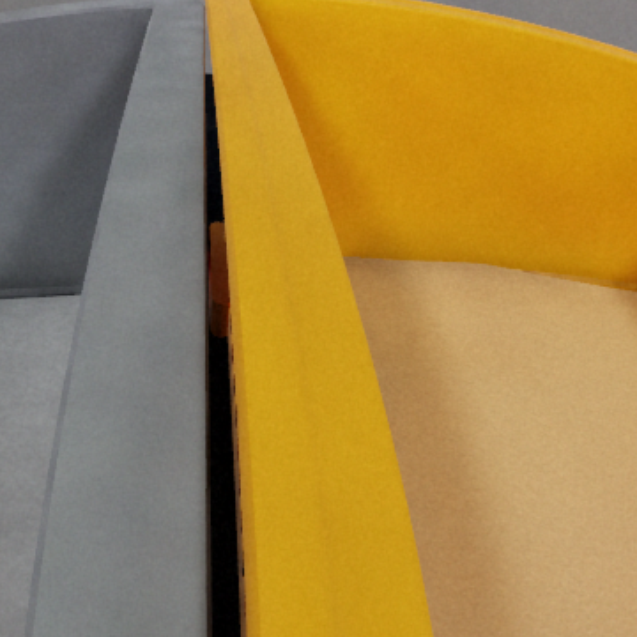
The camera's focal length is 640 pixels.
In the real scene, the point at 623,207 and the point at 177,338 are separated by 26.6cm, point to point.
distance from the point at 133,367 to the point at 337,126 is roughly 19.2cm
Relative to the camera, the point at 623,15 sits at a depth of 52.2cm.
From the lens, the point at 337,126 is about 23.8cm away.
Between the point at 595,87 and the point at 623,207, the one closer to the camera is the point at 595,87.
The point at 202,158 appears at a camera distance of 10.1cm.
